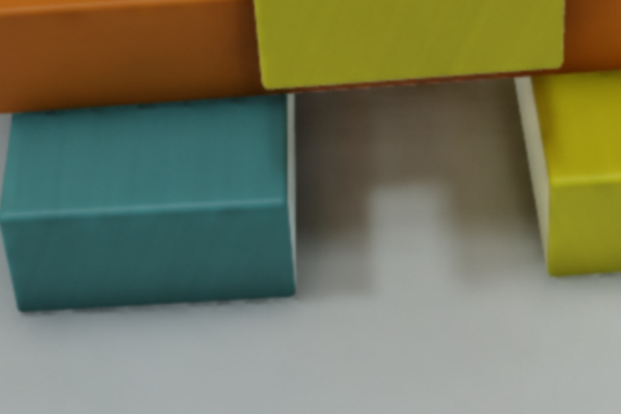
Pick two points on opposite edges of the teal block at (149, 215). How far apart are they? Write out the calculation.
True size ≈ 2.1 cm
Edge pixels: (143, 103), (154, 305)
Apparent size = √((154 − 143)² + (305 − 103)²) = 202 px
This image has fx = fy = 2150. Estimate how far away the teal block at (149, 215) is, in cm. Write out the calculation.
Depth = focal length × true size / apparent size = 2150 × 2.1 / 202 = 22.4 cm
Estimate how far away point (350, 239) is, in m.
0.233
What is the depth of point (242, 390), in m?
0.217
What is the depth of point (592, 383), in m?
0.217
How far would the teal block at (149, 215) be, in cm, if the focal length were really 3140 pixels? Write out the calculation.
Depth = focal length × true size / apparent size = 3140 × 2.1 / 202 = 32.6 cm
